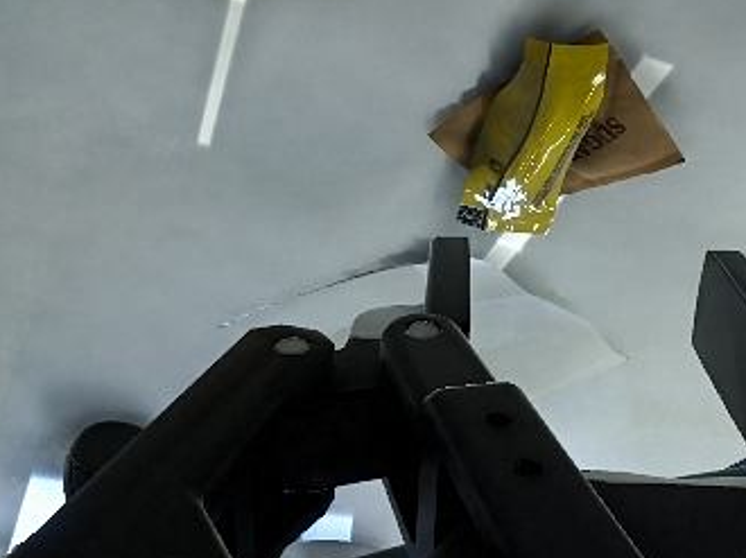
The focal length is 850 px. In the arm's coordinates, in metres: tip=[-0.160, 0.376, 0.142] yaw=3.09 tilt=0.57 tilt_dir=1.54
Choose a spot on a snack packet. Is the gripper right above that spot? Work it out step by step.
Snack packet: at (539, 161)
Going straight down, the gripper lands at: (567, 102)
Offset right in the image ≈ -0.004 m
Offset up in the image ≈ -0.022 m
Image right, in the arm's axes = (cos(yaw), sin(yaw)) = (cos(3.09), sin(3.09)) = (-0.999, 0.052)
Image up, in the arm's axes = (-sin(yaw), cos(yaw)) = (-0.052, -0.999)
Move = offset right × image right + offset up × image up = -0.004 × (-0.999, 0.052) + (-0.022) × (-0.052, -0.999) = (0.005, 0.022) m
Target = tip + move = (-0.160, 0.376) + (0.005, 0.022) = (-0.155, 0.398) m
Length of the move = √(0.005² + 0.022²) = 0.023 m
Lined up (within 0.02 m)? 0.023 ≥ 0.02, so no
